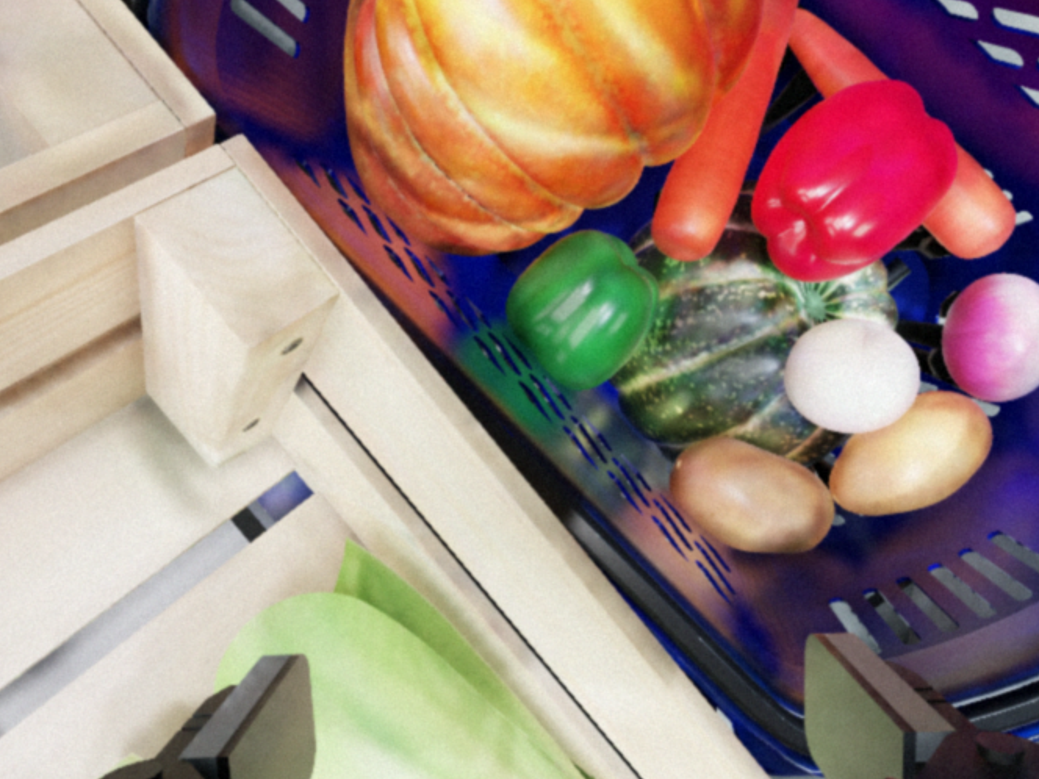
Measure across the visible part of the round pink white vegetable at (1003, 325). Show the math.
Physical size ≈ 6.4 cm
Edge pixels: (1003, 274), (1003, 402)
Size in pixels = 402 − 274 = 128 px
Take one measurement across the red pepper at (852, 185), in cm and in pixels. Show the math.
Physical size ≈ 7.7 cm
Edge pixels: (796, 121), (901, 241)
Size in pixels = √((901 − 796)² + (241 − 121)²) = 159 px
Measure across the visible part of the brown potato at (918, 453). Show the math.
Physical size ≈ 8.3 cm
Edge pixels: (838, 503), (985, 413)
Size in pixels = √((985 − 838)² + (503 − 413)²) = 172 px
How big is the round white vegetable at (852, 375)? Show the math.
Physical size ≈ 5.7 cm
Edge pixels: (852, 319), (852, 433)
Size in pixels = 433 − 319 = 114 px
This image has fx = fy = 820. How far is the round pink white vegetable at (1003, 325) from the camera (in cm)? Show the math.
Depth = focal length × physical size ÷ size in pixels = 820 × 6.4 ÷ 128 = 41.0 cm
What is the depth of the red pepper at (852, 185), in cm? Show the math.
Depth = focal length × physical size ÷ size in pixels = 820 × 7.7 ÷ 159 = 39.7 cm
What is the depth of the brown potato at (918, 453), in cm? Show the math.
Depth = focal length × physical size ÷ size in pixels = 820 × 8.3 ÷ 172 = 39.6 cm
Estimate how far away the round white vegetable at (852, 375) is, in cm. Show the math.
Depth = focal length × physical size ÷ size in pixels = 820 × 5.7 ÷ 114 = 41.0 cm
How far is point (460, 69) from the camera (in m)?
0.321
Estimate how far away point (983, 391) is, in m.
0.418
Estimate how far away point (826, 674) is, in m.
0.130
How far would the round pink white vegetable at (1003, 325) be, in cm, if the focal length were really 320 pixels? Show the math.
Depth = focal length × physical size ÷ size in pixels = 320 × 6.4 ÷ 128 = 16.0 cm
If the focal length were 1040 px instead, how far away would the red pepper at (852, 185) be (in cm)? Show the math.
Depth = focal length × physical size ÷ size in pixels = 1040 × 7.7 ÷ 159 = 50.4 cm
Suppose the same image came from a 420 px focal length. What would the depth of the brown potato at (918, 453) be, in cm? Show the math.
Depth = focal length × physical size ÷ size in pixels = 420 × 8.3 ÷ 172 = 20.3 cm
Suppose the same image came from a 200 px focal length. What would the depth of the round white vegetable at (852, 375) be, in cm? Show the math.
Depth = focal length × physical size ÷ size in pixels = 200 × 5.7 ÷ 114 = 10.0 cm
